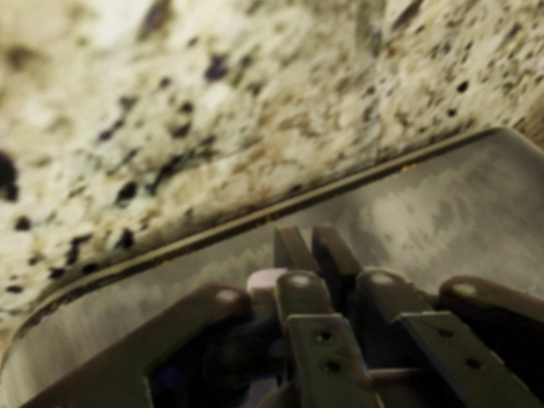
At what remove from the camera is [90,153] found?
0.150 meters

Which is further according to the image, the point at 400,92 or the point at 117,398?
the point at 400,92

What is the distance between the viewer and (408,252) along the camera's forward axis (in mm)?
190

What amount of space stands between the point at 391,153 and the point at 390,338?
150mm

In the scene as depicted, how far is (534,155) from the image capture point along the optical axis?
235mm

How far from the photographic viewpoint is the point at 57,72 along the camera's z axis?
127 millimetres

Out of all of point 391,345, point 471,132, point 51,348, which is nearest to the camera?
point 391,345

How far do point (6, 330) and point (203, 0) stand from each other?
0.140 meters

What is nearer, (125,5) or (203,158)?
(125,5)

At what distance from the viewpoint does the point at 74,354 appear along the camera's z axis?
0.502 feet

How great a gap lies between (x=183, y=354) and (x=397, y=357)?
0.042m

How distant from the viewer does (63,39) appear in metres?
0.122

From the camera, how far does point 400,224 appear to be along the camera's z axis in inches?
7.80

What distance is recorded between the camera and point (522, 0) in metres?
0.214

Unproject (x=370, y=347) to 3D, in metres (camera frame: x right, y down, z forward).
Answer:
(0.022, 0.032, 0.119)

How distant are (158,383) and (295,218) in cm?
10.9

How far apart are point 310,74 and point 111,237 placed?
0.091m

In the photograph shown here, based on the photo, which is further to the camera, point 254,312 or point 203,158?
point 203,158

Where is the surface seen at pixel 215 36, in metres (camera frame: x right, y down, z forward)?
(-0.016, -0.047, 0.145)

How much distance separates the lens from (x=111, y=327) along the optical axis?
15.8 cm

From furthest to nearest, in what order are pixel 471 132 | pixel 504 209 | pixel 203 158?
pixel 471 132
pixel 504 209
pixel 203 158

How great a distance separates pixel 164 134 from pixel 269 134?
0.141ft

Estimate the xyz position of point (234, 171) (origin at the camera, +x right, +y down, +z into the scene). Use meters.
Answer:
(-0.014, -0.012, 0.193)
